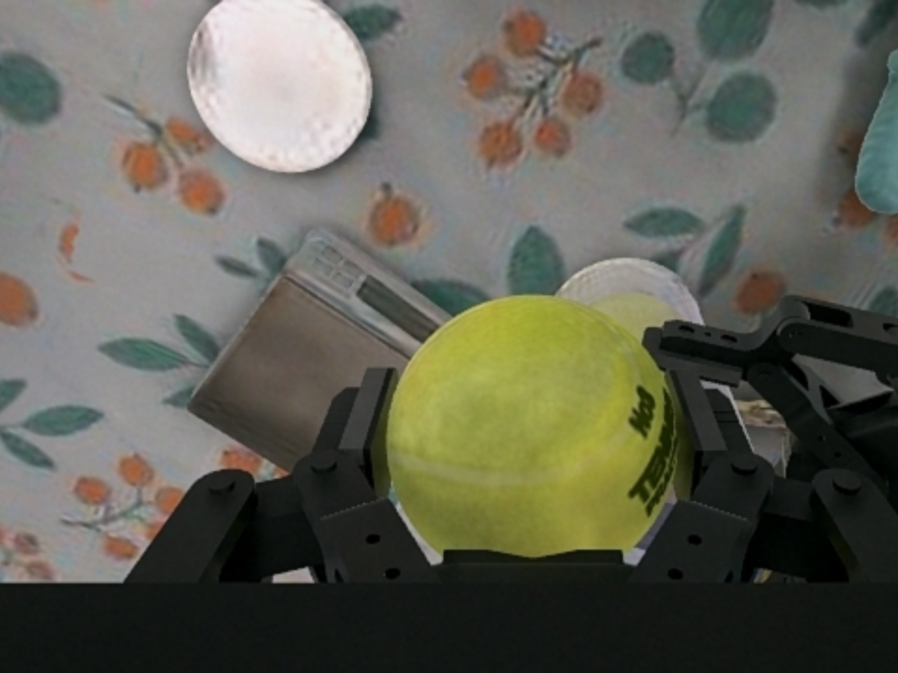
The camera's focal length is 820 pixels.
### Where is the white round lid located at (294,79) left-right relative to the gripper fingers, and how far? [cm] No need to be exact. Return JSON. Positive means right.
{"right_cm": -10}

### How much more must the gripper move forward for its fingers to be level with the white round lid located at (294,79)? [cm] No need to be exact. Return JSON.
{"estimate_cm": 18}

### In the picture from the camera on the wrist, what's the up/down difference between the white round lid located at (294,79) and the gripper's direction line? [cm] No need to be exact. Return JSON. Count down as positive.
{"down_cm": -5}

